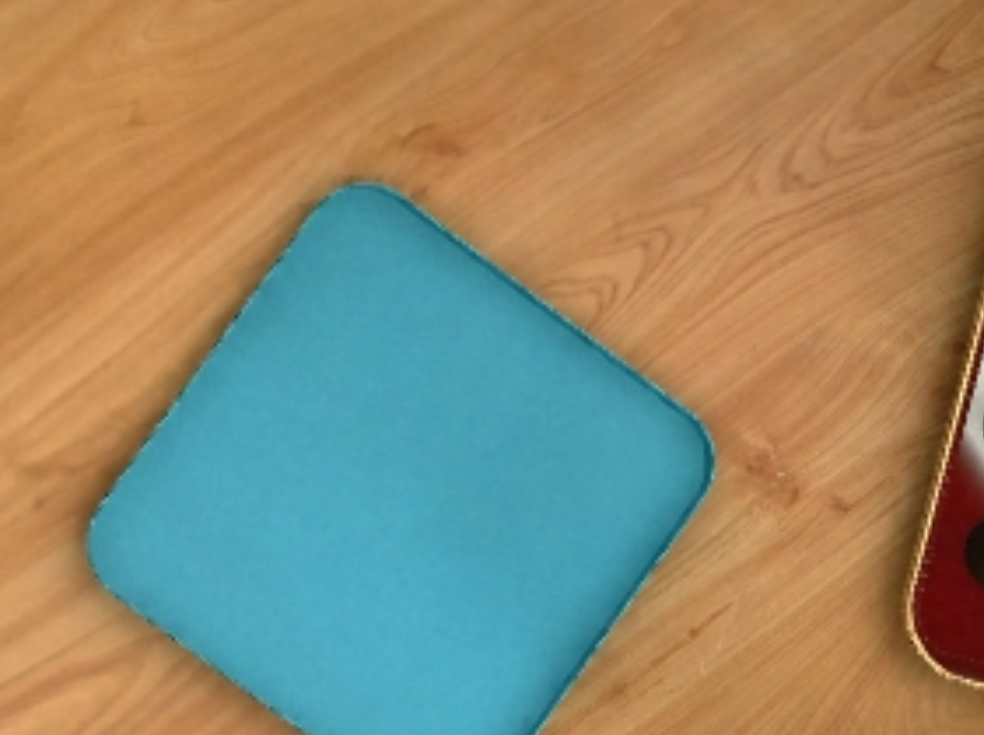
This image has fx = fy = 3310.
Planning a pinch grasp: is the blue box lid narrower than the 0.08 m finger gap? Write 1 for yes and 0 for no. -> 0
